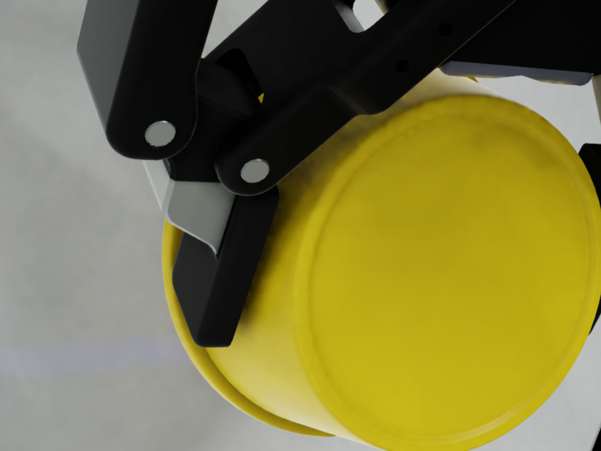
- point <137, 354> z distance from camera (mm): 364
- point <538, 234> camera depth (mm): 268
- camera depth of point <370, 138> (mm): 246
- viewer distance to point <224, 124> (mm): 228
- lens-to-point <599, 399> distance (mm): 418
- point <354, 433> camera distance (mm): 257
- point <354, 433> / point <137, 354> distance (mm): 120
